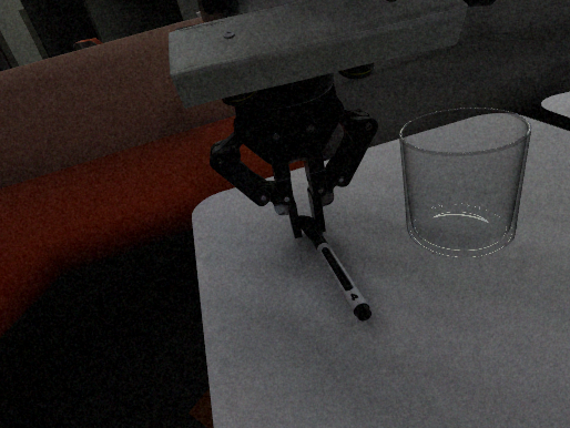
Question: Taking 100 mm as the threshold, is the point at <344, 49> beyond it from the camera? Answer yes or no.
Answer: yes

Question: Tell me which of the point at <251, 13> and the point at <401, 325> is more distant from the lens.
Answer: The more distant is the point at <401, 325>.

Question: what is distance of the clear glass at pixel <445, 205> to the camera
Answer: Close to 258 mm.

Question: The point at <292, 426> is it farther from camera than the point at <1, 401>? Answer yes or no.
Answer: no

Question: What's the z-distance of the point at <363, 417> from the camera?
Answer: About 201 mm.

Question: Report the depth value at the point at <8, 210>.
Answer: Somewhere near 1024 mm.

